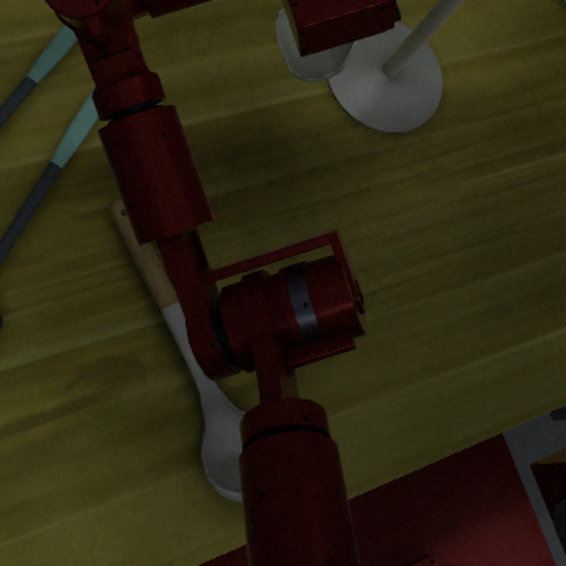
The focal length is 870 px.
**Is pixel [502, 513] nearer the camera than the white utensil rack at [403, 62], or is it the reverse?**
white utensil rack at [403, 62]

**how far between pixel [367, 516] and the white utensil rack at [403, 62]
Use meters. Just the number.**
0.730

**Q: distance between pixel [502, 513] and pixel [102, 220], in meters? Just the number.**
0.890

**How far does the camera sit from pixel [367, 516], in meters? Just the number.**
1.360

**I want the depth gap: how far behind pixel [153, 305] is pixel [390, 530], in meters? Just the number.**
0.511

